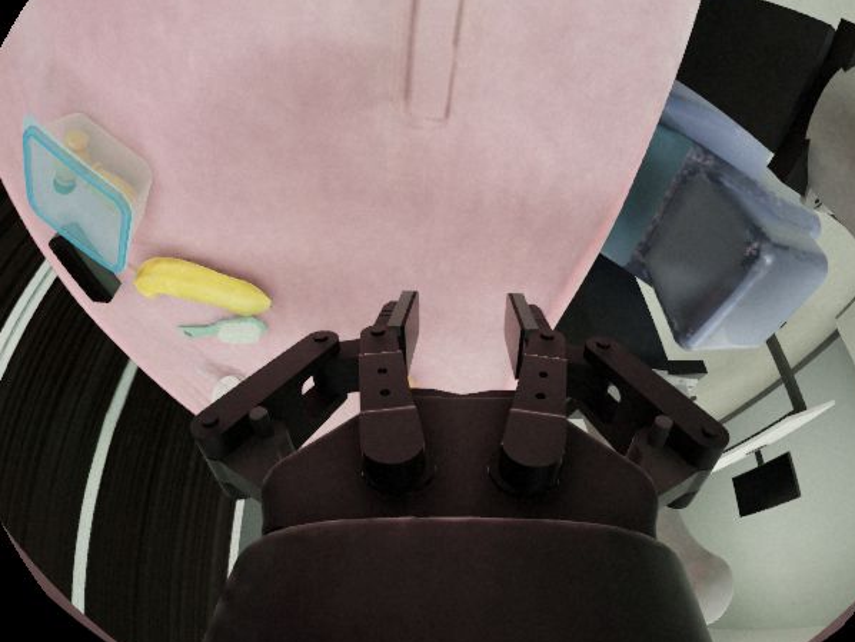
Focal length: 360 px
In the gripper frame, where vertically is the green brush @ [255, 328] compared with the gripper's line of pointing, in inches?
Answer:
4.5in down
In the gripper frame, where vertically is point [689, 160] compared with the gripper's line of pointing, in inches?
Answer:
3.4in up
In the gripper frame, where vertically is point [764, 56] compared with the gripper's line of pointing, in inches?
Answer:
7.9in up
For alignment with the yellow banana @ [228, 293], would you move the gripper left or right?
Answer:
Left
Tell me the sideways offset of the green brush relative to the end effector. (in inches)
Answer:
9.7in left
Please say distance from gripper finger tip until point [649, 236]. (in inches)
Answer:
17.7in
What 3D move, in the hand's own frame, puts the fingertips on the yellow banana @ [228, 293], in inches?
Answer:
9.1in left, 1.8in down, 5.3in forward
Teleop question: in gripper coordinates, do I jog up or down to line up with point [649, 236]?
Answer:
Down
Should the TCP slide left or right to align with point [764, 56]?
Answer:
Right
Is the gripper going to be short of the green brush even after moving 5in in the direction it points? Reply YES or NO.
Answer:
YES
